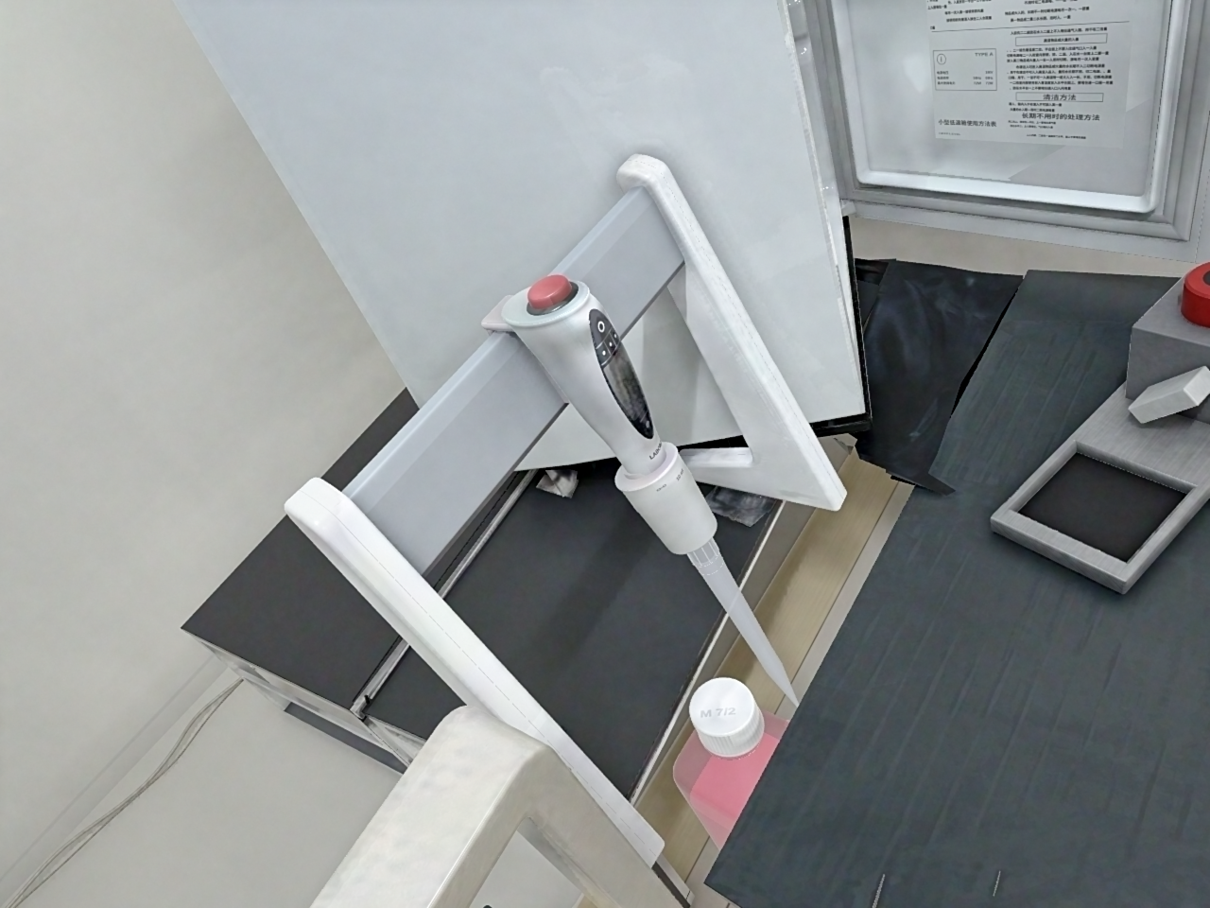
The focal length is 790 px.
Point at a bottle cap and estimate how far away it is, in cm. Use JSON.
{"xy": [719, 704], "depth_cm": 47.7}
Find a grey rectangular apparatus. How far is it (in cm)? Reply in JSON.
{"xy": [1115, 474], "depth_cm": 52.1}
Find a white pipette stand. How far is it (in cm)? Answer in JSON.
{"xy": [486, 420], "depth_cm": 37.9}
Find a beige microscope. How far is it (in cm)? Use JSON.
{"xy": [492, 777], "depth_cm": 26.7}
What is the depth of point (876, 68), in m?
0.67
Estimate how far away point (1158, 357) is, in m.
0.51
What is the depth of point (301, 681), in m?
0.65
